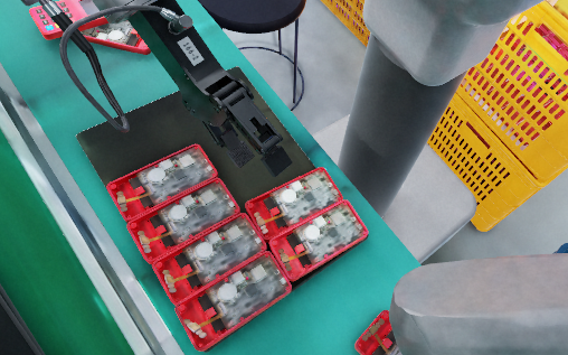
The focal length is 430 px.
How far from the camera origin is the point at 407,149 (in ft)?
2.570

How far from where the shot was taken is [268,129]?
34.0 cm

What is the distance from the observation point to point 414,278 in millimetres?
260

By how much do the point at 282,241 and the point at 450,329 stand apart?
1.280ft

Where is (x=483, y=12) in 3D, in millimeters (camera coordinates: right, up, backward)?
(207, 172, -404)

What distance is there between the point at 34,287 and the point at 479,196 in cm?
115.3

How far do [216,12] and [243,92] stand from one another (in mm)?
974

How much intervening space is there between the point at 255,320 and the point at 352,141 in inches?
16.14

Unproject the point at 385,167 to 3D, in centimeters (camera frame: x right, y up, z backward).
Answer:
(20.9, 2.0, -84.9)

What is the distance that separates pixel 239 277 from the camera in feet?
1.890

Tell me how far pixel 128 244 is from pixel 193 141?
160mm

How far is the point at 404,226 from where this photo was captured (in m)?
1.141

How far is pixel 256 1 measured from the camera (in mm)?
1240

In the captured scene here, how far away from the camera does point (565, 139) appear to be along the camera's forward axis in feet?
2.995

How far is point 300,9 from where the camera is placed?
124.4 centimetres

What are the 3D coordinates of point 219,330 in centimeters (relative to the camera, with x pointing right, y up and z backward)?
(-6.6, -17.8, -55.1)

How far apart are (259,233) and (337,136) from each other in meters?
0.722

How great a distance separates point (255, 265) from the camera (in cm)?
58.3
